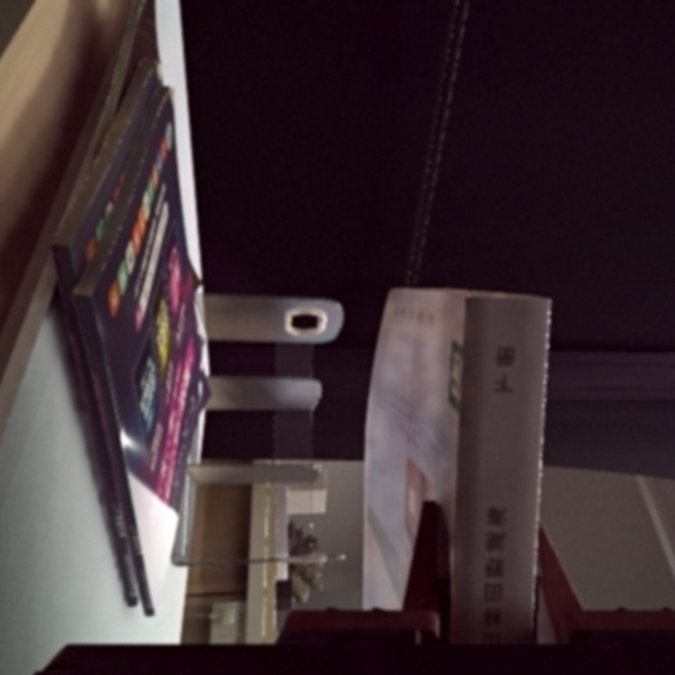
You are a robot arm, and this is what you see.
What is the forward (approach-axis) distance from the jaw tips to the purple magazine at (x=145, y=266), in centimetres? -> Looks like 17.5 cm.
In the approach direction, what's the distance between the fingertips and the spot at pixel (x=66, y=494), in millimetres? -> It's 105 mm.
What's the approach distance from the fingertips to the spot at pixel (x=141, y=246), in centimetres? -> 16.6 cm forward.
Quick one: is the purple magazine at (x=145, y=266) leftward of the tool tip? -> Yes
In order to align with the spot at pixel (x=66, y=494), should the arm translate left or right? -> Left, judging by the image.
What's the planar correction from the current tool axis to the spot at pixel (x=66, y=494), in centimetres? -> It's 16.5 cm left and 3.2 cm down in the gripper's frame.
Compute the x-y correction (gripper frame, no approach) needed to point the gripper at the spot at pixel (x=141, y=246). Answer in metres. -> Move 0.151 m left and 0.068 m up.
